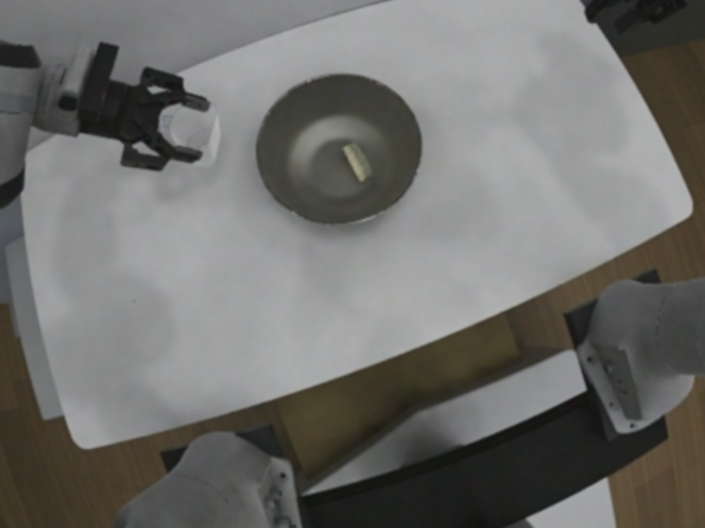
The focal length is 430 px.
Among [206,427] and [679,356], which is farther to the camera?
[206,427]

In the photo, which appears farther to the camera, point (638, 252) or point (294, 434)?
point (638, 252)

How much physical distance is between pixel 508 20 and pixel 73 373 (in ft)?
3.228

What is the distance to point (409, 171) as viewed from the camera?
0.563m

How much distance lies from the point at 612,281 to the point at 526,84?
99.8 cm

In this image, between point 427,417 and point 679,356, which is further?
point 427,417

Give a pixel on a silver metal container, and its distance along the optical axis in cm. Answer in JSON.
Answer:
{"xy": [291, 127], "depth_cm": 59.9}

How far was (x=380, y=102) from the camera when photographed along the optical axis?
1.893 feet

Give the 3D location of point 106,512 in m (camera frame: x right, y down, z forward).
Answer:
(-0.925, 0.956, 1.247)

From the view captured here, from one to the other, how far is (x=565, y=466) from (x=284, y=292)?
491 mm

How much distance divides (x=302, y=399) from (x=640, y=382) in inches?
32.34

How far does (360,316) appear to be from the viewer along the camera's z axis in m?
0.596

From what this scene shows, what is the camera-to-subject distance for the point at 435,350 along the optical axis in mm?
1076

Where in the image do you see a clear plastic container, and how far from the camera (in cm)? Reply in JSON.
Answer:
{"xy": [195, 125], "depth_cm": 56.9}

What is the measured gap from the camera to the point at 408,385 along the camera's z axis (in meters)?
1.065

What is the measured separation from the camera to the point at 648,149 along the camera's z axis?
0.620 meters

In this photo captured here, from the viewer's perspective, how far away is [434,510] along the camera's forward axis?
0.529 metres

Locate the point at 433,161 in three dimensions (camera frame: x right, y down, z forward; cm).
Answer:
(12.2, -15.3, 62.3)

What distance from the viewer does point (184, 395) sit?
58.5 centimetres
